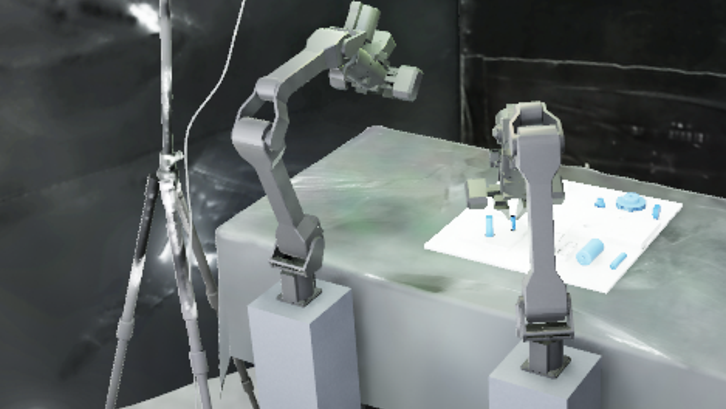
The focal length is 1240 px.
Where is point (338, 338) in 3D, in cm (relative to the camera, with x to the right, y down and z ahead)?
(-4.6, 25.1, 232.8)

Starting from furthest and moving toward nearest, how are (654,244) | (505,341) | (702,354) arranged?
(654,244) > (505,341) > (702,354)

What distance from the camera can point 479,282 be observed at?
2.318m

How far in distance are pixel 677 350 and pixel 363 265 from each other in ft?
2.078

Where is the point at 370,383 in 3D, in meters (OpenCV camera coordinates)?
(0.015, 0.355, 2.466)

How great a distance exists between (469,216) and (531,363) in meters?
0.564

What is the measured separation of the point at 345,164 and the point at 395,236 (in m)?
0.371

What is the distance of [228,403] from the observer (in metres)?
3.301

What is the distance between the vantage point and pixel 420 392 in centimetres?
240.4

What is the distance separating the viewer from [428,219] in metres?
2.561

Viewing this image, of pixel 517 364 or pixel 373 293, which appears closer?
pixel 517 364

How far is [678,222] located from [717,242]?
0.105 m

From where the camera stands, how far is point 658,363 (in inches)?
81.41

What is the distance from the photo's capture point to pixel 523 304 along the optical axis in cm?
202.0

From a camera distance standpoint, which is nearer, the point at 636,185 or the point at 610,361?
the point at 610,361

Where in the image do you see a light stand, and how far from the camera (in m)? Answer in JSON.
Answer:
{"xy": [188, 299], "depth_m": 2.478}

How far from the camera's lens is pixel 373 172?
109.39 inches

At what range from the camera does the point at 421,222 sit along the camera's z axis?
2550mm
